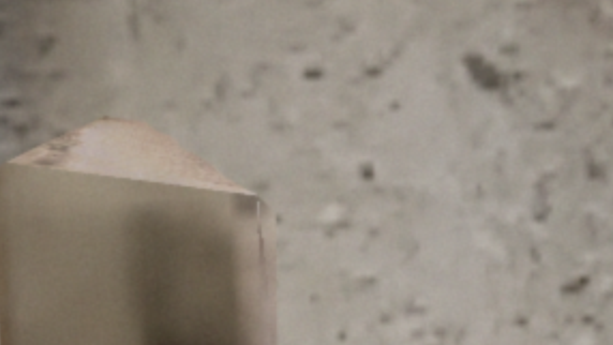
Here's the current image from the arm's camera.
Depth of point x=129, y=245 from the viewer? Roughly is fine. Say it as you would aloud.
Answer: Two inches
What's the depth to point x=223, y=223? Roughly is fine. Say it as you would aloud.
Answer: Two inches
Find the distance between point x=247, y=305 and the camera. Roughly is fine. Say it as you would aloud.
Answer: Two inches
How far is point x=50, y=294 from where the picture was taken? Roughly is fine. Say it as you would aloud.
Answer: Two inches
Estimate depth: point x=41, y=301. Roughly is fine. Say it as you would aloud.
Answer: Two inches
I want to know how far point x=202, y=275 is from the camera. Roughly is fine. Say it as you would aloud.
Answer: Two inches
